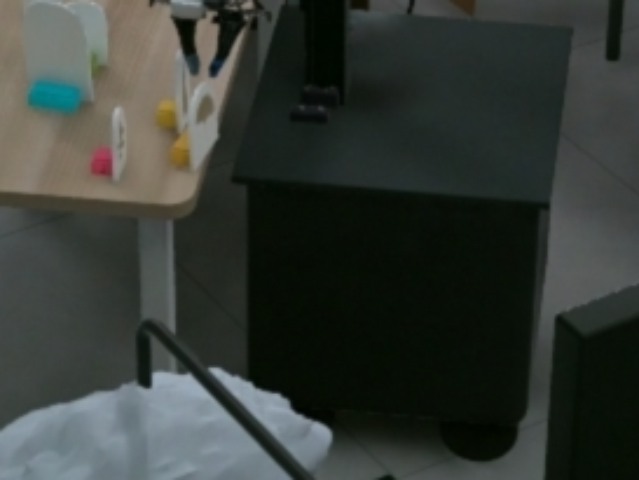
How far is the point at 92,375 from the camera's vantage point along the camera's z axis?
185.43 inches

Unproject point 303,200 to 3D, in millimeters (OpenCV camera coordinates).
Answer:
(-24, -58, 4265)

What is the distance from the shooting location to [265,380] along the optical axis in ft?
14.64

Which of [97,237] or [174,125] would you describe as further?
[97,237]

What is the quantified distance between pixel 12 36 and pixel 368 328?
0.70 metres

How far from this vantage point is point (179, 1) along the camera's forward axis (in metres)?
3.73

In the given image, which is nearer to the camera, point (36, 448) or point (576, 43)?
point (36, 448)

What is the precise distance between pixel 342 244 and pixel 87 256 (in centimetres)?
80.8

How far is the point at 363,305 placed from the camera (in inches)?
171.53

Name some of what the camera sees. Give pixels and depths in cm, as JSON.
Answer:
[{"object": "white panel", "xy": [183, 148], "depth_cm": 384.0}]

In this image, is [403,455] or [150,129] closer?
[150,129]

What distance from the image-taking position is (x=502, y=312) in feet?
14.20

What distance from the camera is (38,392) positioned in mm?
4674

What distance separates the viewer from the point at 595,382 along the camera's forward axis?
2.26 meters

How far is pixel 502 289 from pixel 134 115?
0.67 m

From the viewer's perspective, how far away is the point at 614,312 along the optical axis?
2248mm

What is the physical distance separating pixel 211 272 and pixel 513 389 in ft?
2.42

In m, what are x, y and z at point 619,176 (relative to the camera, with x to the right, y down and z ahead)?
(0.534, -0.113, 5.200)
